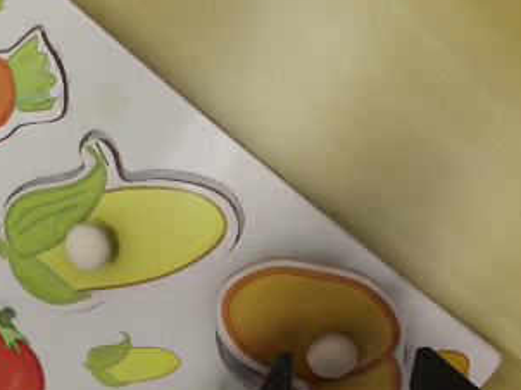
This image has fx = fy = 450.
The gripper-frame move from the fingertips to the spot at pixel (19,106) is 9.8 cm left, 5.4 cm up and 4.1 cm forward.
In the photo, the spot at pixel (426,297) is found to the right of the gripper.
With respect to the gripper tips, the lateral displacement of the spot at pixel (477,259) is 4.3 cm right.
For the arm to point straight at the spot at pixel (477,259), its up/down shift in the gripper's own frame is 0.5 cm up.
Counting only the direction the gripper points, the spot at pixel (477,259) is ahead of the jaw tips by 3.7 cm.
